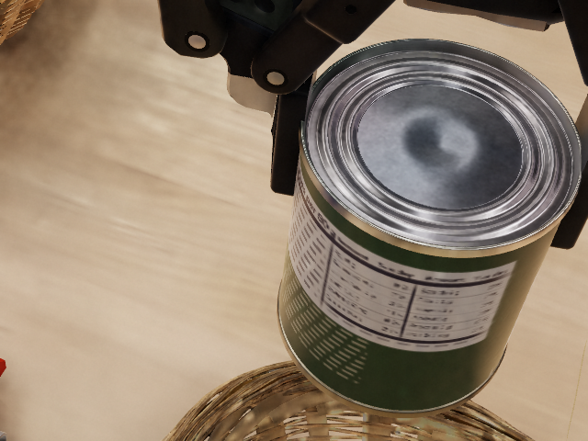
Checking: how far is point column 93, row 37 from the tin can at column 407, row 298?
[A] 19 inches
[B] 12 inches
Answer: B
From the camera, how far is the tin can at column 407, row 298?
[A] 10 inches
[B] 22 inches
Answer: A
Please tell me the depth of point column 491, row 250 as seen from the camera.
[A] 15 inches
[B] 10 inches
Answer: B
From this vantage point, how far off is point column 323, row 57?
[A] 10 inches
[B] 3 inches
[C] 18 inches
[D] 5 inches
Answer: A
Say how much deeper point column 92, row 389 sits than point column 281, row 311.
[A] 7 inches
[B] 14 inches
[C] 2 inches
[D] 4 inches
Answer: D
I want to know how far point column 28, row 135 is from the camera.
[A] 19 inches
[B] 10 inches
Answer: A
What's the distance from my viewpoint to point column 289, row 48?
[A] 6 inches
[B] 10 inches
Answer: B
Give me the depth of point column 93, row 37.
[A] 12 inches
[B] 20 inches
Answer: B
